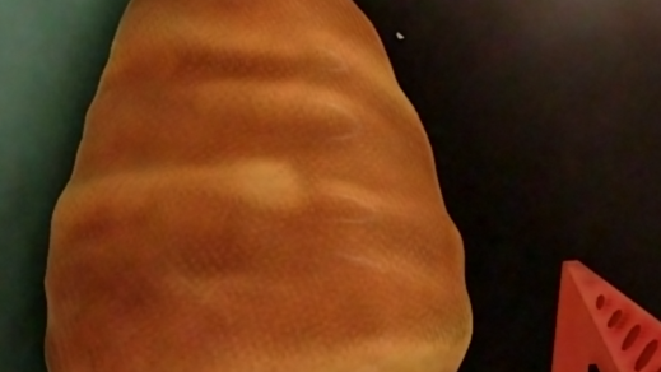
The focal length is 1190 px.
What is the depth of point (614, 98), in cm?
29.2
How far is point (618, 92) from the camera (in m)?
0.292
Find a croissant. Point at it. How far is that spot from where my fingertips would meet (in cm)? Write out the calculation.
Where the fingertips would meet: pixel (258, 300), depth ~ 20.0 cm
Croissant: pixel (236, 184), depth ~ 17.8 cm
Ahead = object depth - fingertip depth = 17.8 - 20.0 = -2.2 cm
Right of the fingertips ~ -0.2 cm
Down from the fingertips ~ -2.1 cm
Straight-line distance = sqrt(ahead**2 + right**2 + down**2) = sqrt((-2.2)**2 + (-0.2)**2 + (-2.1)**2) = 3.0 cm
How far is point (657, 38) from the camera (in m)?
0.301
